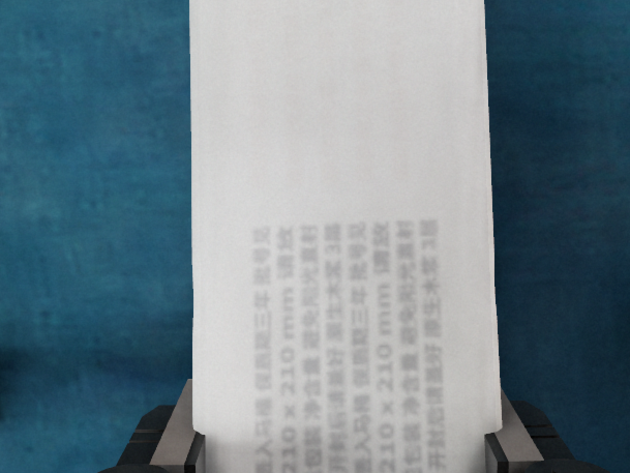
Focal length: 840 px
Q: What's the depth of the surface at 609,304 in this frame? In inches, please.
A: 8.7 inches, roughly.
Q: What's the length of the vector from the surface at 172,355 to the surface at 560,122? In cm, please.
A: Roughly 12.1 centimetres.
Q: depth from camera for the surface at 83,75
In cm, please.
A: About 23.2 centimetres from the camera.
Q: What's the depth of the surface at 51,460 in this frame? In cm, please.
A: The depth is 21.8 centimetres.
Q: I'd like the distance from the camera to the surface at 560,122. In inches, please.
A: Approximately 9.0 inches.
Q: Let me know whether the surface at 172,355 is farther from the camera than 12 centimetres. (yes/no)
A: yes
